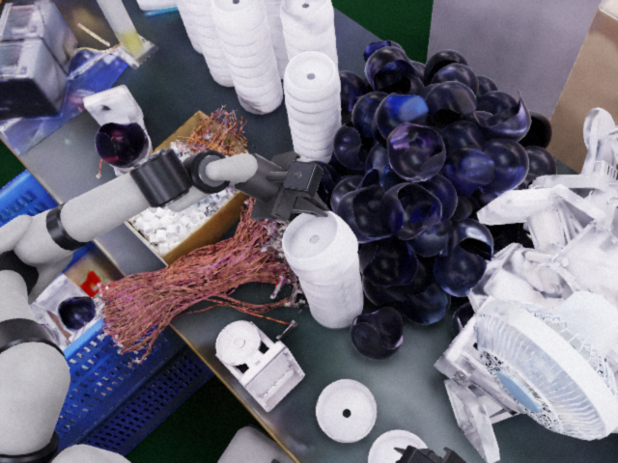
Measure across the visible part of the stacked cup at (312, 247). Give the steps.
Actual span ≈ 10.5 cm
Edge pixels: (286, 261), (350, 229)
Span in the image = √((350 − 286)² + (261 − 229)²) = 72 px
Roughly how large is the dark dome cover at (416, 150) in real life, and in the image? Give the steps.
Actual span ≈ 10.7 cm
Edge pixels: (416, 124), (416, 182)
Span in the image = 182 − 124 = 58 px
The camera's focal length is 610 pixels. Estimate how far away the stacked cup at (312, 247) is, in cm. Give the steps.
Distance from the camera = focal length × actual span ÷ span in the image = 610 × 10.5 ÷ 72 = 89.0 cm
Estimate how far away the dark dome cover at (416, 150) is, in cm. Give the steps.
Distance from the camera = focal length × actual span ÷ span in the image = 610 × 10.7 ÷ 58 = 112.5 cm
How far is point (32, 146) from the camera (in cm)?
149.3
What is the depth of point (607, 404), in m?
0.703
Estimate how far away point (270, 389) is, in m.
1.157
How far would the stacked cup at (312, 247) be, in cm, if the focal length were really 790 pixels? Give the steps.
Distance from the camera = focal length × actual span ÷ span in the image = 790 × 10.5 ÷ 72 = 115.2 cm
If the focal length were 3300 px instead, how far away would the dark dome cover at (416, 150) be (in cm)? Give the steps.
Distance from the camera = focal length × actual span ÷ span in the image = 3300 × 10.7 ÷ 58 = 608.8 cm
